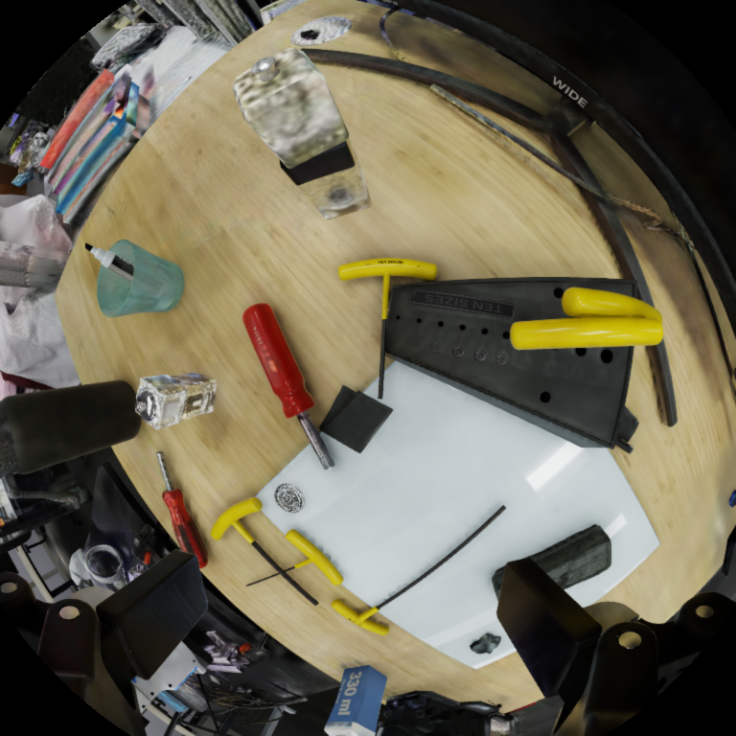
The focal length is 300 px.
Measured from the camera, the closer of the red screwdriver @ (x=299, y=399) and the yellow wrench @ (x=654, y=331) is the yellow wrench.
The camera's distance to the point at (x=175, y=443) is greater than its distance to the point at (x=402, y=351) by 8 cm.
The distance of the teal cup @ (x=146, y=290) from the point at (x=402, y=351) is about 24 cm.
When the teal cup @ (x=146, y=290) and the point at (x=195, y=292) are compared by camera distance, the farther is the point at (x=195, y=292).
